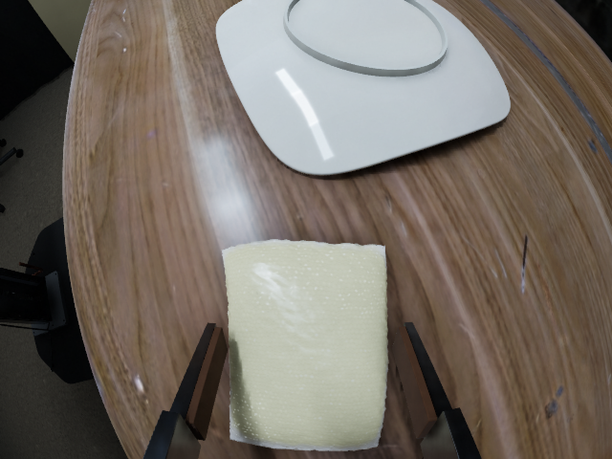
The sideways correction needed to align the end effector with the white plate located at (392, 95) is 4.9 cm to the right.
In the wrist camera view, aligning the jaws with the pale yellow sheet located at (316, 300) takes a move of 0.2 cm to the right and 1.2 cm up.
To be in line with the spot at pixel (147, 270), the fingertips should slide 9.1 cm to the left.
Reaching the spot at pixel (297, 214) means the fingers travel 0.6 cm to the left, 3.3 cm up and 5.8 cm forward.
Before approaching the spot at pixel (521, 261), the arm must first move 13.3 cm to the right and 1.1 cm up.
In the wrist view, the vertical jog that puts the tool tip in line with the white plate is 9.8 cm up.
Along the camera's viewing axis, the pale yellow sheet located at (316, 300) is 12.5 cm out.
